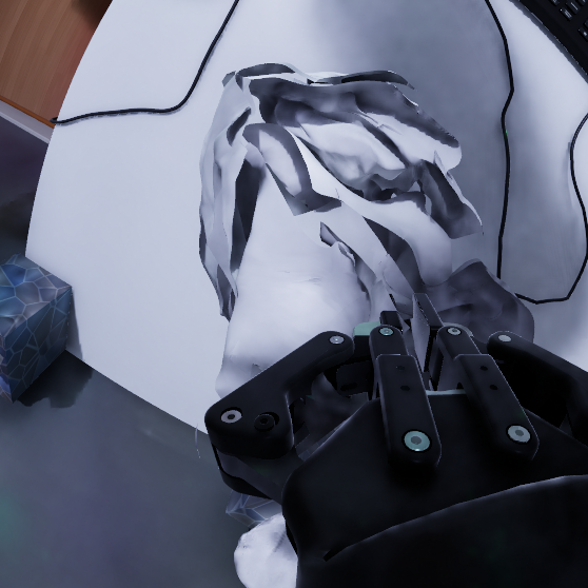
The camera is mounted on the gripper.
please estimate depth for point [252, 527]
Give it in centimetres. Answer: It's roughly 32.9 centimetres from the lens.
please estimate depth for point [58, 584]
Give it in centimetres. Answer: It's roughly 19.7 centimetres from the lens.
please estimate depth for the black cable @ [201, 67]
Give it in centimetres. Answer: It's roughly 25.9 centimetres from the lens.
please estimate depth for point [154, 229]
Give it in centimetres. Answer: It's roughly 33.1 centimetres from the lens.
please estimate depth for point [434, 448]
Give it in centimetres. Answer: It's roughly 6.3 centimetres from the lens.
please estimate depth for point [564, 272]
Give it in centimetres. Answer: It's roughly 29.1 centimetres from the lens.
